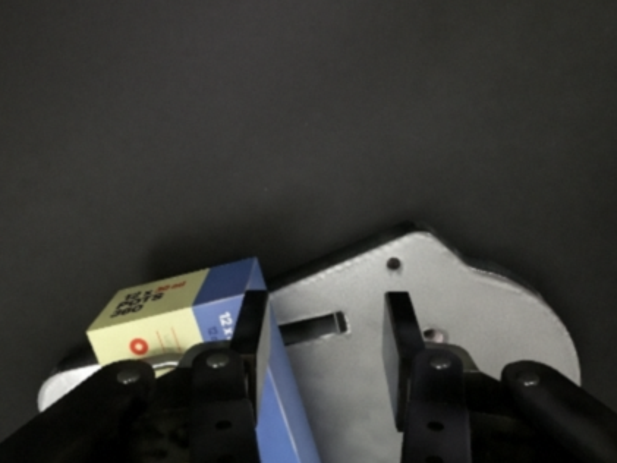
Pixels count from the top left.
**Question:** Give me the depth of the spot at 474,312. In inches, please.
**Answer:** 11.8 in

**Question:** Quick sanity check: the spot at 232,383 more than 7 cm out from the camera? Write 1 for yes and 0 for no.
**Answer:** 1

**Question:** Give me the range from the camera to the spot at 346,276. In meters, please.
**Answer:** 0.296 m

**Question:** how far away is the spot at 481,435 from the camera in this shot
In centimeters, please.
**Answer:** 12.8 cm

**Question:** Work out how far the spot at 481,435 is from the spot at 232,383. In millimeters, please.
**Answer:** 54 mm

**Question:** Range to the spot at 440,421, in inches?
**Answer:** 4.1 in

